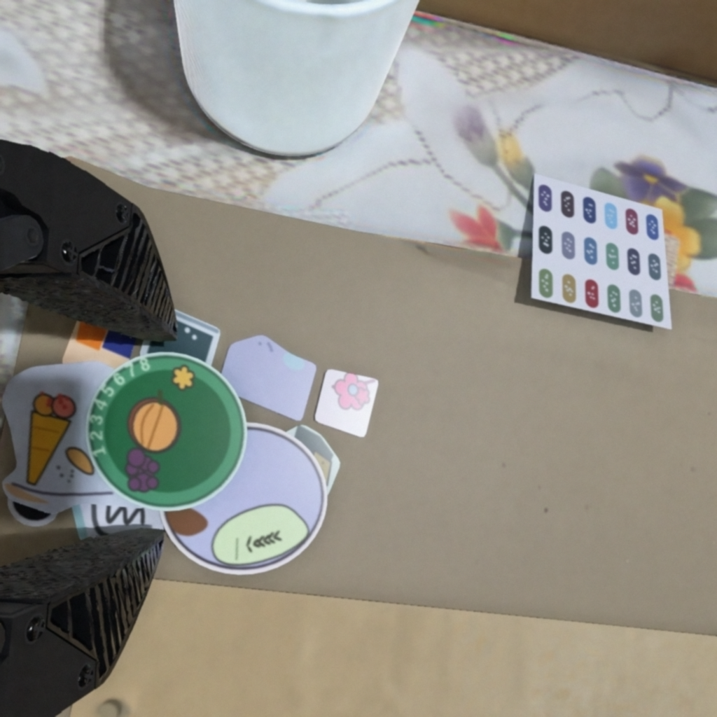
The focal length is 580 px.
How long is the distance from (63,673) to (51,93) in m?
0.195

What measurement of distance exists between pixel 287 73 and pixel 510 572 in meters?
0.195

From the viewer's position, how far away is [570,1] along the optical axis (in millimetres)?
238

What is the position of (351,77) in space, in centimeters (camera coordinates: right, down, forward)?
(-0.2, -8.8, 18.3)

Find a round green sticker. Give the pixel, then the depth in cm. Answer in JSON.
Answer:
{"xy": [167, 402], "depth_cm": 20.2}

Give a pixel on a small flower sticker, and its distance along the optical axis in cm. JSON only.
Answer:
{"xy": [340, 405], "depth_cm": 21.9}

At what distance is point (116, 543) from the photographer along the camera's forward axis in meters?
0.166

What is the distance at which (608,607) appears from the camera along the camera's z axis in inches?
9.24

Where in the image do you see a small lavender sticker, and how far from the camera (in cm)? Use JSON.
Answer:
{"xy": [278, 386], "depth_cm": 21.5}

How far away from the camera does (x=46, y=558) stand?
0.150 metres

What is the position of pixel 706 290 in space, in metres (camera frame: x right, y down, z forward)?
(0.159, -0.031, 0.266)

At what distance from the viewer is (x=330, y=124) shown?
209 mm

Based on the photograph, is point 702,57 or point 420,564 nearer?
point 420,564

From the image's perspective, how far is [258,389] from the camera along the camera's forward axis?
0.214 metres

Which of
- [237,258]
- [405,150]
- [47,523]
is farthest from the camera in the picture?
[405,150]

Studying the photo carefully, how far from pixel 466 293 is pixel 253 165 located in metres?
0.099

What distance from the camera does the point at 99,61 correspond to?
0.220 meters

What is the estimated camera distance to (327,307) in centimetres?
22.5

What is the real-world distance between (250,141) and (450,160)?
3.32 inches

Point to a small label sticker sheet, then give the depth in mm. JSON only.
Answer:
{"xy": [610, 254], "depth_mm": 249}

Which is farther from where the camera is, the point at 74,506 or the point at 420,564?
the point at 420,564
